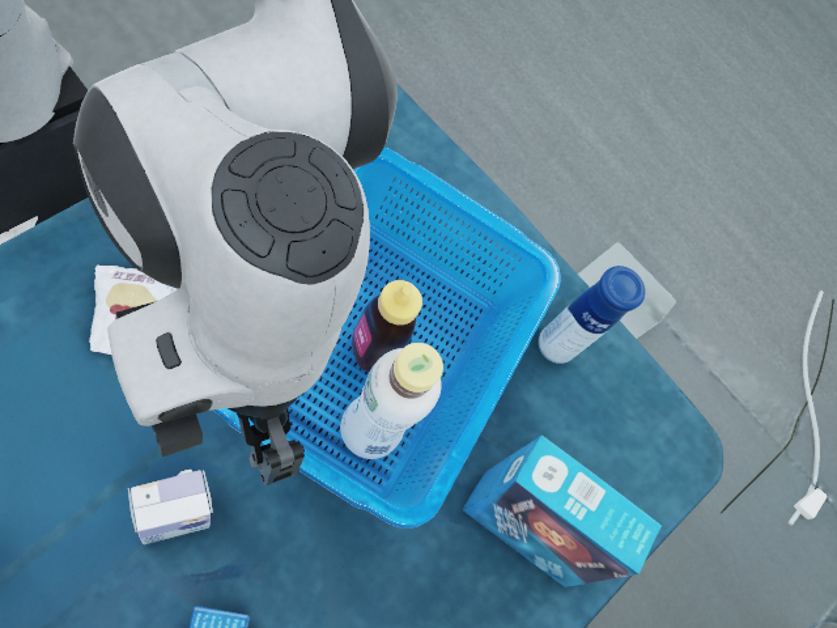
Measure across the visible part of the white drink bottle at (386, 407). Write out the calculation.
Real size ≈ 5.6 cm
Edge pixels: (362, 388), (410, 426)
Size in the image = √((410 − 362)² + (426 − 388)²) = 61 px
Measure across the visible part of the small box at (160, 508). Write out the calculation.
Real size ≈ 6.9 cm
Edge pixels: (130, 516), (210, 495)
Size in the image = √((210 − 130)² + (516 − 495)²) = 83 px
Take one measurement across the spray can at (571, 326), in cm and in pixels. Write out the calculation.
Real size ≈ 4.9 cm
Edge pixels: (559, 313), (589, 345)
Size in the image = √((589 − 559)² + (345 − 313)²) = 44 px
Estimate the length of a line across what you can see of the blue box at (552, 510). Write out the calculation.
Real size ≈ 17.6 cm
Edge pixels: (494, 466), (637, 574)
Size in the image = √((637 − 494)² + (574 − 466)²) = 179 px
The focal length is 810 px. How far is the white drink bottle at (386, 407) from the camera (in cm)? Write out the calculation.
Distance = focal length × real size ÷ size in the image = 810 × 5.6 ÷ 61 = 74.4 cm
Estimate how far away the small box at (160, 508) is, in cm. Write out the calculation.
Distance = focal length × real size ÷ size in the image = 810 × 6.9 ÷ 83 = 67.3 cm
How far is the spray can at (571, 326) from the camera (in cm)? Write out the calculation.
Distance = focal length × real size ÷ size in the image = 810 × 4.9 ÷ 44 = 90.2 cm
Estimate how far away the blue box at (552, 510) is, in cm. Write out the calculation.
Distance = focal length × real size ÷ size in the image = 810 × 17.6 ÷ 179 = 79.6 cm
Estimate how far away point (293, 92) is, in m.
0.423
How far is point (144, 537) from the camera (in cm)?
74.2
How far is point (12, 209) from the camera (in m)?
1.003
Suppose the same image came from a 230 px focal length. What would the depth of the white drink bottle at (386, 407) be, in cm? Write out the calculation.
Distance = focal length × real size ÷ size in the image = 230 × 5.6 ÷ 61 = 21.1 cm
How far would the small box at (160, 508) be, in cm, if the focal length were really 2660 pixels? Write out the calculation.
Distance = focal length × real size ÷ size in the image = 2660 × 6.9 ÷ 83 = 221.1 cm
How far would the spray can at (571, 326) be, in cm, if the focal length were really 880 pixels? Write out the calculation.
Distance = focal length × real size ÷ size in the image = 880 × 4.9 ÷ 44 = 98.0 cm
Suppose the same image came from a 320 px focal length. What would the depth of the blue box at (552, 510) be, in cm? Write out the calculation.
Distance = focal length × real size ÷ size in the image = 320 × 17.6 ÷ 179 = 31.5 cm
